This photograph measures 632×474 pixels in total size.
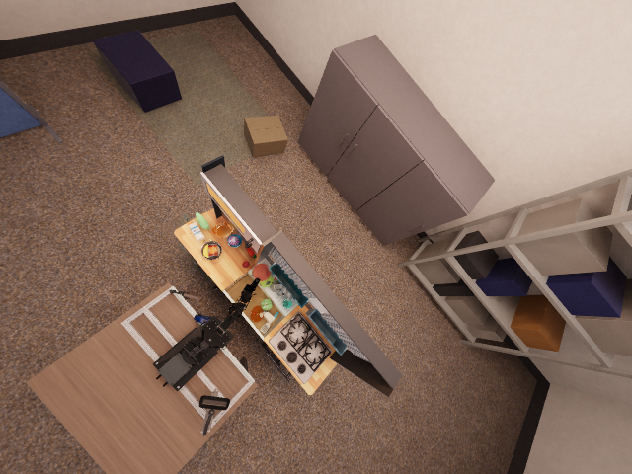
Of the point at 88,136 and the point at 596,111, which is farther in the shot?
the point at 88,136

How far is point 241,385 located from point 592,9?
2.25m

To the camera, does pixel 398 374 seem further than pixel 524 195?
No

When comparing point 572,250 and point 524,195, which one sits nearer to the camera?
point 572,250

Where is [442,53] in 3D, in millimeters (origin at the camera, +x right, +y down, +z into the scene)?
(773, -1116, 1326)

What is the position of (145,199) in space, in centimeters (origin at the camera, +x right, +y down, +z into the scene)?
(-123.7, -26.9, 158.1)

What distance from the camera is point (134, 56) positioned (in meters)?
1.56

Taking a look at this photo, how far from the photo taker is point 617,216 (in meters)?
0.90

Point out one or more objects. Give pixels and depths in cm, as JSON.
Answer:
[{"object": "dark rectangular box", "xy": [147, 68], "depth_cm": 156.9}, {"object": "cardboard box", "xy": [267, 141], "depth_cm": 180.9}]

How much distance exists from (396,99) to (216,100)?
1.57 m

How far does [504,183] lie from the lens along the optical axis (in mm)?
1500

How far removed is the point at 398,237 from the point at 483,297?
0.77 meters

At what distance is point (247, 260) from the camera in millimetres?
1192

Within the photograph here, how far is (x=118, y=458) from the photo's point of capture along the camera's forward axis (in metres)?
0.84

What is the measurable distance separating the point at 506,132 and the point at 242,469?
2.66m

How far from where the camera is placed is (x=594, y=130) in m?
1.09

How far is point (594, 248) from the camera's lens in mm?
1105

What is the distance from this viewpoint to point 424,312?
2107 mm
